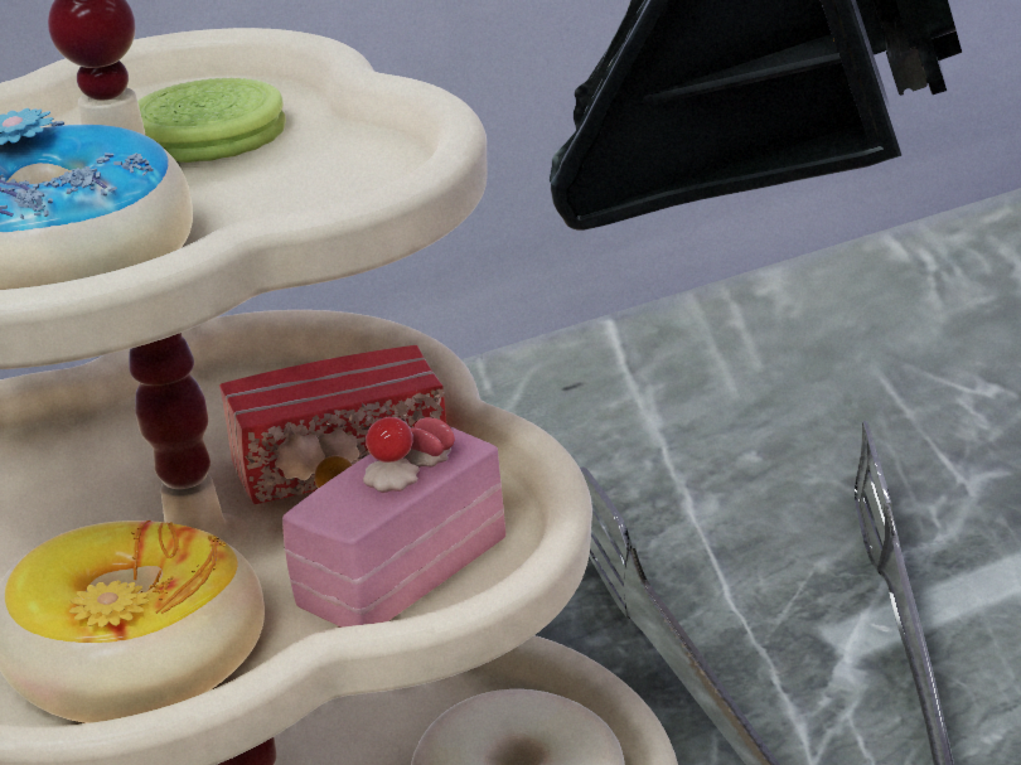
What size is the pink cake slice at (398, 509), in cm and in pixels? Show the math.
Real size: about 7.2 cm
Edges: (291, 587), (490, 443)
Size in pixels = sqrt((490 - 291)^2 + (587 - 443)^2) = 246 px
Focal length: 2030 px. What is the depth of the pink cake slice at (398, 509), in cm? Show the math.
Depth = focal length * real size / size in pixels = 2030 * 7.2 / 246 = 59.4 cm
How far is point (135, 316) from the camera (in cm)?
48.6
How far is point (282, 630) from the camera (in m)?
0.581
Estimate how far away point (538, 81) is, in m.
0.942
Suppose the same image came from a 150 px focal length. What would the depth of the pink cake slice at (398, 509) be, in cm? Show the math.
Depth = focal length * real size / size in pixels = 150 * 7.2 / 246 = 4.4 cm
